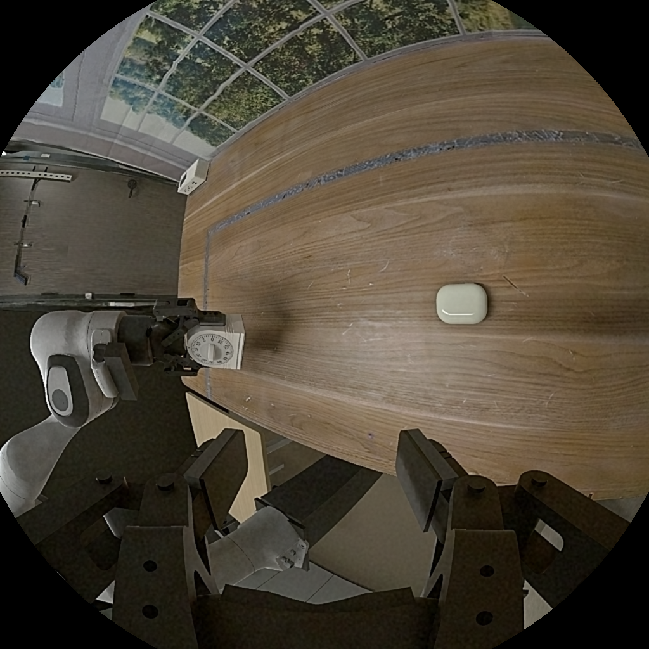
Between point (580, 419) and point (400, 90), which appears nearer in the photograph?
point (580, 419)

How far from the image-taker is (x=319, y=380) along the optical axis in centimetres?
39.7

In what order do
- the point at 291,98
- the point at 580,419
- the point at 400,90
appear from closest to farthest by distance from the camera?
the point at 580,419 → the point at 400,90 → the point at 291,98

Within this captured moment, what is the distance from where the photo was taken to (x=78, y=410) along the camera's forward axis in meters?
0.214

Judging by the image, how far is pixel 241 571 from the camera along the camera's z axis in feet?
1.048

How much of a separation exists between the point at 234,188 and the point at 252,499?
4.259 feet

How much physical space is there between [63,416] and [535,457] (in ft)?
2.059

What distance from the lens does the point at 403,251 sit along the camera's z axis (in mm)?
307

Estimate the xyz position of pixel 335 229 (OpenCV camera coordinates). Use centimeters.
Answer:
(1.7, -14.6, 36.8)

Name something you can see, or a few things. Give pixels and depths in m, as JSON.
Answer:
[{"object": "small white case", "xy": [460, 310], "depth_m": 0.249}, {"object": "white timer", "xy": [229, 349], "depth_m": 0.349}, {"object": "white box", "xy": [196, 171], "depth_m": 0.602}]

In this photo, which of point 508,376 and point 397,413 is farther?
point 397,413

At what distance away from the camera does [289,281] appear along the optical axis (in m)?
0.428

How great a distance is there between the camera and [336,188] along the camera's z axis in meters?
0.363

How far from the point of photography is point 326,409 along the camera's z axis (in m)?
0.391

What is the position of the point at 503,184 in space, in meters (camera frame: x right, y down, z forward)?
(0.218, -0.171, 0.218)

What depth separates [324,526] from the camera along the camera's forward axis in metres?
0.524

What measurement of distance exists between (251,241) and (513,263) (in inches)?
18.35

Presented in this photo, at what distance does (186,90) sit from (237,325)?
22.99 inches
